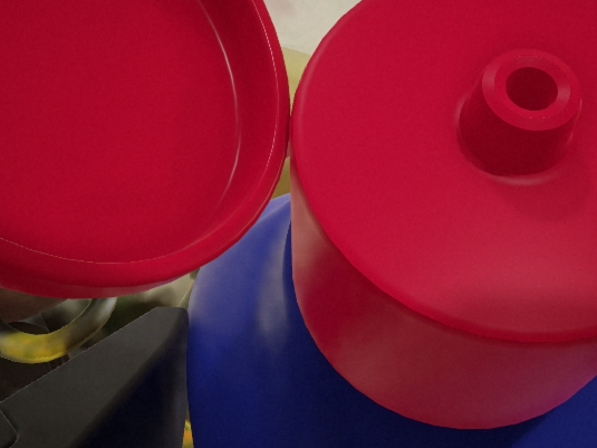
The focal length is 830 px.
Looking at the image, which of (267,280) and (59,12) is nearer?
(59,12)

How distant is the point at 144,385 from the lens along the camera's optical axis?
8.5cm

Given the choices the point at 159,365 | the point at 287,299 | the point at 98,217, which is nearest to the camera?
the point at 98,217

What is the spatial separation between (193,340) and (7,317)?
0.36 meters

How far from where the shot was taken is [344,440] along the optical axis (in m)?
0.06

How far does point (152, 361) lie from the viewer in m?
0.09

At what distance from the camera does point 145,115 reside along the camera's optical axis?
47 millimetres

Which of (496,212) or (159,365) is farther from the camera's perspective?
(159,365)

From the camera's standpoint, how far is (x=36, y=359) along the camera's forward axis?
364mm

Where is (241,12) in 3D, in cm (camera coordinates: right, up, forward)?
(-0.3, 1.3, 5.1)

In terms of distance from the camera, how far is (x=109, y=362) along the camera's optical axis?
87 millimetres

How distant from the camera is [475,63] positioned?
4.9 cm

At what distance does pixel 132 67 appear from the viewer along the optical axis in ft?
0.16

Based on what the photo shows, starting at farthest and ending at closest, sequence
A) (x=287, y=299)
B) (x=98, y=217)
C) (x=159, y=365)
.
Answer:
(x=159, y=365), (x=287, y=299), (x=98, y=217)

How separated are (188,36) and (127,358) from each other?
0.05m

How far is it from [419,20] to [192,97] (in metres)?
0.01

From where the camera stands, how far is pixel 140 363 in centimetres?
8.6

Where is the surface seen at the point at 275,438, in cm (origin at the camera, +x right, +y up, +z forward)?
(-0.2, -1.9, 7.5)

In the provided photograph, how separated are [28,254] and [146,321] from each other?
6.6 cm

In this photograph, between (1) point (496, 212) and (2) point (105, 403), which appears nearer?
(1) point (496, 212)

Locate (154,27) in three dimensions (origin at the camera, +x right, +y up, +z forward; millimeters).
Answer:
(-8, 12, 50)

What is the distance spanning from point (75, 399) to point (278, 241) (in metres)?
0.02
